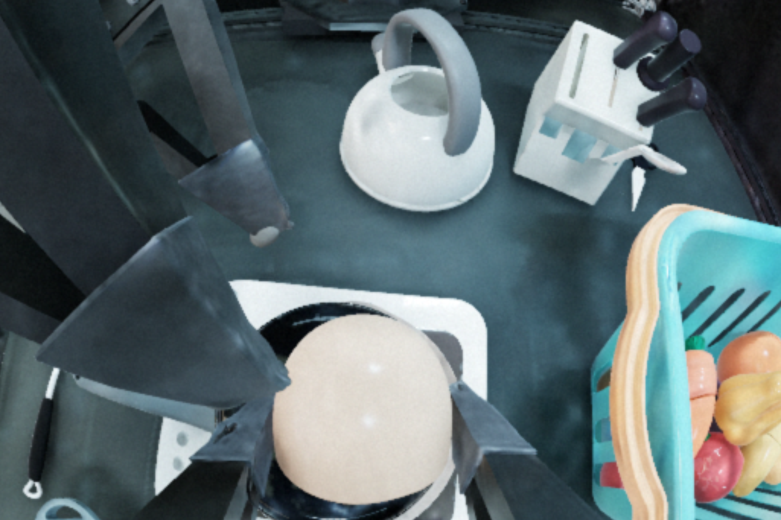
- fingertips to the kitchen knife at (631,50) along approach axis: 16.3 centimeters
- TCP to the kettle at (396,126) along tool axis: 19.8 centimeters
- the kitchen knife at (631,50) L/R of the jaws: Right
